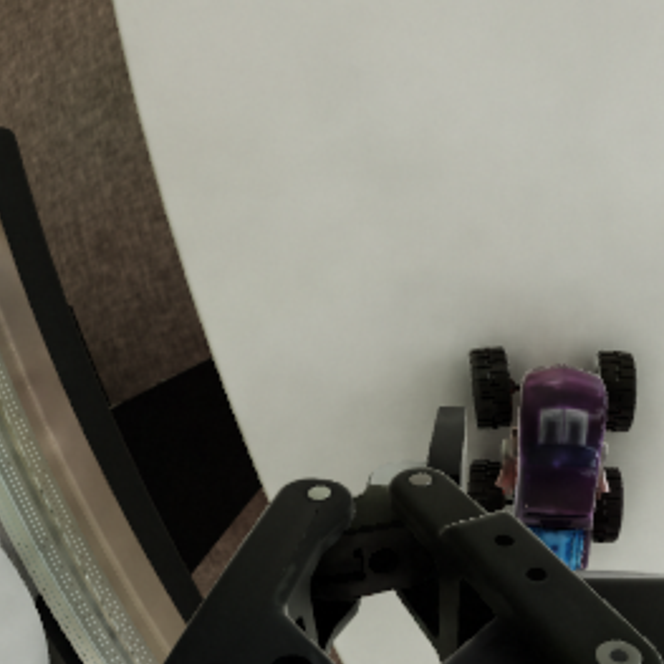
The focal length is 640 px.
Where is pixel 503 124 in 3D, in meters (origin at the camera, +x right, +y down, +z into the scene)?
(0.054, -0.072, 0.205)

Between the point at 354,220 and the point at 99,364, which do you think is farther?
the point at 99,364

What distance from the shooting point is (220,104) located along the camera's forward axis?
227 millimetres

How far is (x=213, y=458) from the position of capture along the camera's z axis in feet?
1.69

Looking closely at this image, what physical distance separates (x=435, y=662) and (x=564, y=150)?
0.21 meters

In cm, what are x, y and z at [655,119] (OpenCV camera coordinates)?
(10.4, -7.7, 19.2)

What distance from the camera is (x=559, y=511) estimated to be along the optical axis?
16.9 centimetres

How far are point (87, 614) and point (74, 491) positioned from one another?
0.06 metres

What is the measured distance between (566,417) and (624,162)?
93mm

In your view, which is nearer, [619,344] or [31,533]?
[619,344]

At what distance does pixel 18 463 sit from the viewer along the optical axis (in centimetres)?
30.3

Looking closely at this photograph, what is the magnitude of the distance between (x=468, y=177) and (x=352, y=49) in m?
0.06

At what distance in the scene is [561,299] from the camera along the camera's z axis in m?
0.21

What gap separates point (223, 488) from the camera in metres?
0.51

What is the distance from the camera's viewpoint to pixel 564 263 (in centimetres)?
20.6

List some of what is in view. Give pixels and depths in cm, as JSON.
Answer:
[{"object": "purple toy car", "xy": [544, 468], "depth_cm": 16.9}]

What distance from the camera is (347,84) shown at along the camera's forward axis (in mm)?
216

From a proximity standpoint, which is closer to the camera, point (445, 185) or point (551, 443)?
point (551, 443)
